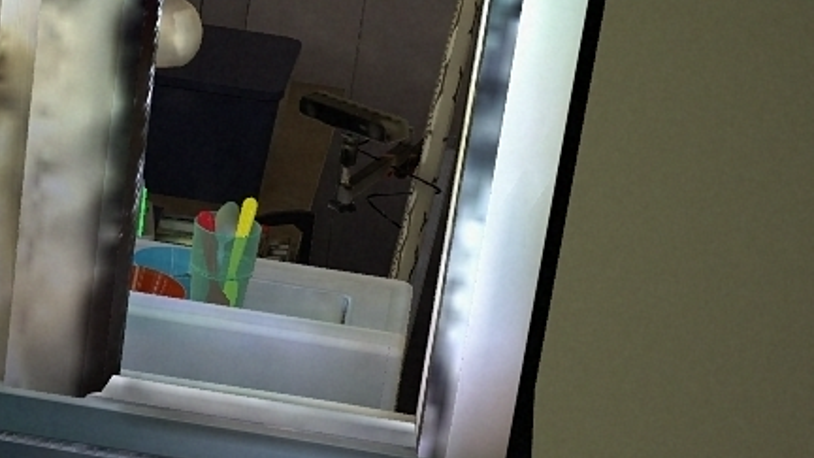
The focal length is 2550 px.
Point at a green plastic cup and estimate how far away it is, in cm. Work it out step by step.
Pixel: (219, 285)
Edge pixels: (190, 258), (254, 265)
Apparent size = √((254 - 190)² + (265 - 258)²) = 64 px
Physical size ≈ 8.2 cm
Distance from the camera = focal length × physical size / apparent size = 2550 × 8.2 / 64 = 326.7 cm
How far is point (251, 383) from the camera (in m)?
2.887
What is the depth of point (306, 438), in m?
2.616
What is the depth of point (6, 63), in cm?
254.3
